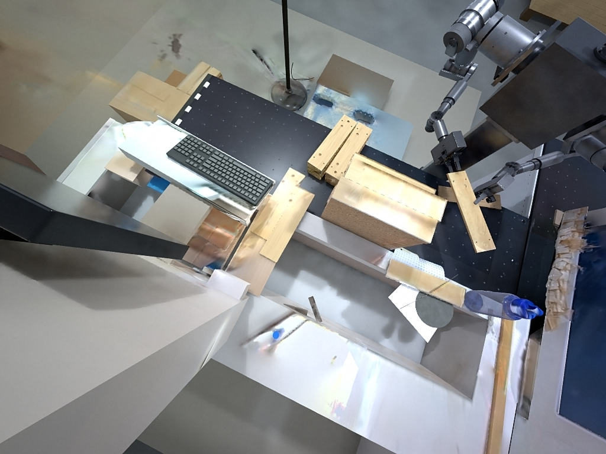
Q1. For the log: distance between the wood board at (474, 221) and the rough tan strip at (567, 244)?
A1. 487 millimetres

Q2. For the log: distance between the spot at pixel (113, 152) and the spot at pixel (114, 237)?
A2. 1041 millimetres

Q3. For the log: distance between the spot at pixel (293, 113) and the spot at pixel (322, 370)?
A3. 1385 millimetres

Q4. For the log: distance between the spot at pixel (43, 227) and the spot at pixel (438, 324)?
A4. 1234 millimetres

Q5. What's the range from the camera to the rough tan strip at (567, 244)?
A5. 952 millimetres

